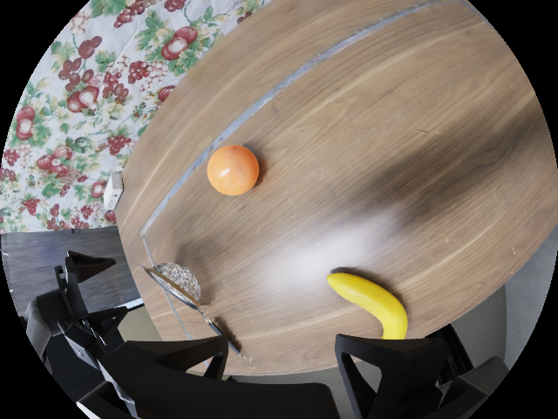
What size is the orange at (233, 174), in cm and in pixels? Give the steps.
Real span ~ 7.0 cm
Edge pixels: (233, 144), (233, 195)
Span in the image = 195 - 144 = 51 px
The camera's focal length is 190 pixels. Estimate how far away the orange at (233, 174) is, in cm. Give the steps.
Depth = focal length * real span / span in the image = 190 * 7.0 / 51 = 26.1 cm
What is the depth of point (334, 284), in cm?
23.1
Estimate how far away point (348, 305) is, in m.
0.250
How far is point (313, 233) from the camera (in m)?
0.269
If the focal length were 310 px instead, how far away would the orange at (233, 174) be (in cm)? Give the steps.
Depth = focal length * real span / span in the image = 310 * 7.0 / 51 = 42.5 cm
